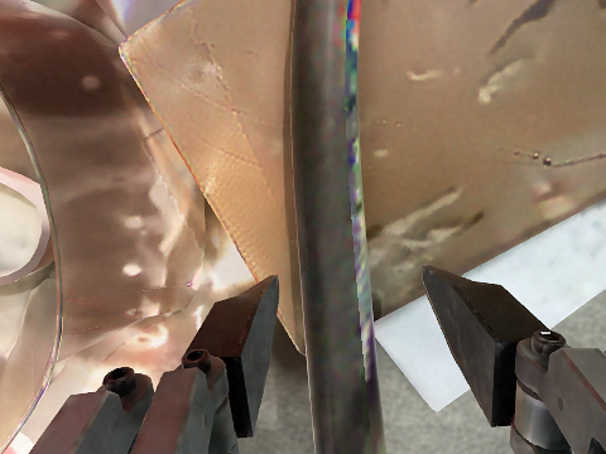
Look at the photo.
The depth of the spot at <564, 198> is 165 mm.
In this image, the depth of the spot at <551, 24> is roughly 157 mm.
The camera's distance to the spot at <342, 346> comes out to 152 mm.
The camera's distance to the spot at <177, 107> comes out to 174 mm.
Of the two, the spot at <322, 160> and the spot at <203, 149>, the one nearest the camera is the spot at <322, 160>.
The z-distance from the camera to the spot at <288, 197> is 176 mm.
